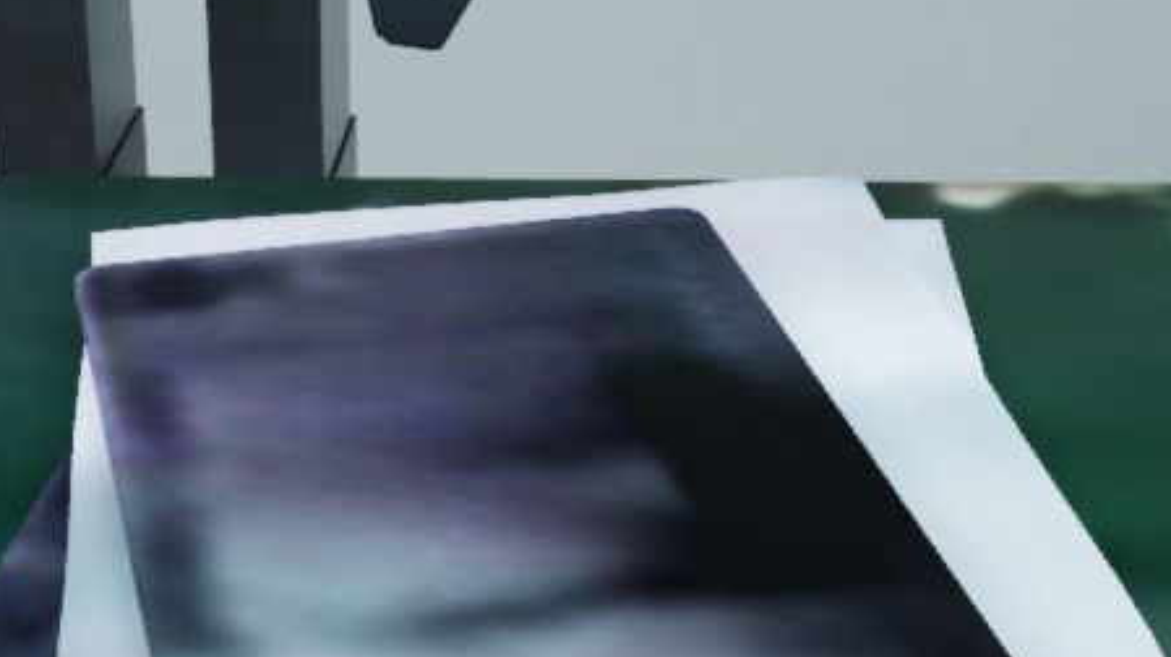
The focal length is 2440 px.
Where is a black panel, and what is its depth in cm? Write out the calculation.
Position in the image: (382, 439)
Edge pixels: (138, 598), (896, 490)
Apparent size = sqrt((896 - 138)^2 + (598 - 490)^2) = 766 px
Actual size ≈ 15.5 cm
Distance from the camera = focal length * actual size / apparent size = 2440 * 15.5 / 766 = 49.4 cm
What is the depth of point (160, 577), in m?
0.478
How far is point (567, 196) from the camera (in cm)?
63.2
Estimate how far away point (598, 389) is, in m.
0.535
